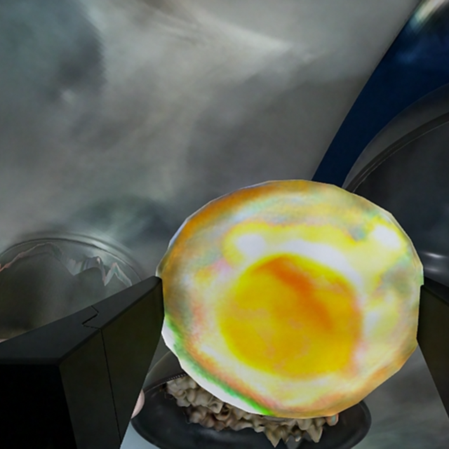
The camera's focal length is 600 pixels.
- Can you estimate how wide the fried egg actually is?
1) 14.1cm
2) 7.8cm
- 2
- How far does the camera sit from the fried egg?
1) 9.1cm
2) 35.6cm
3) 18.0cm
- 3
